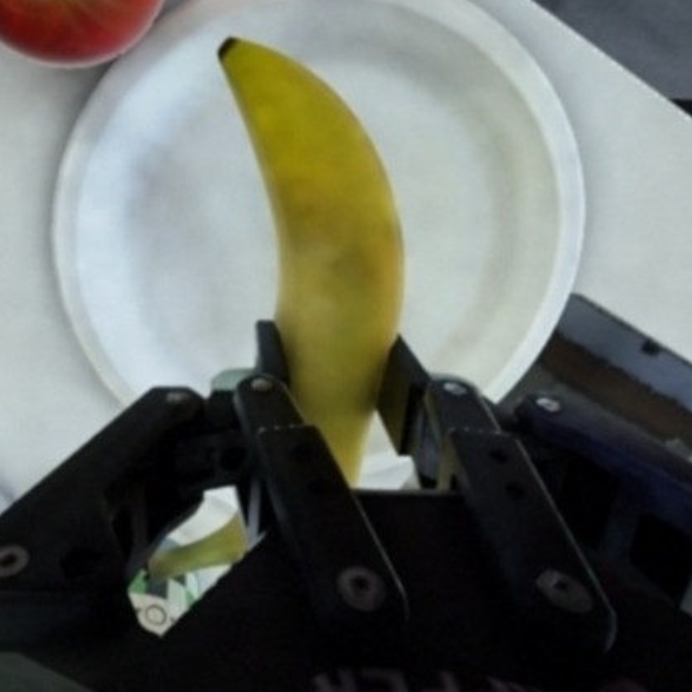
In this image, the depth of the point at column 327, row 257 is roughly 14 cm.
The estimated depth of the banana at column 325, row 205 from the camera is 13 cm.
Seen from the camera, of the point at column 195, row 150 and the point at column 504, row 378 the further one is the point at column 504, row 378.
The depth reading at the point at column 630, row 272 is 30 cm.
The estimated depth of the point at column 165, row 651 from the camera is 7 cm.
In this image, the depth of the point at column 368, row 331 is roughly 15 cm.
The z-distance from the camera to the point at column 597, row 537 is 13 cm.
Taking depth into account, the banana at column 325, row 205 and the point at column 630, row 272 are 21 cm apart.
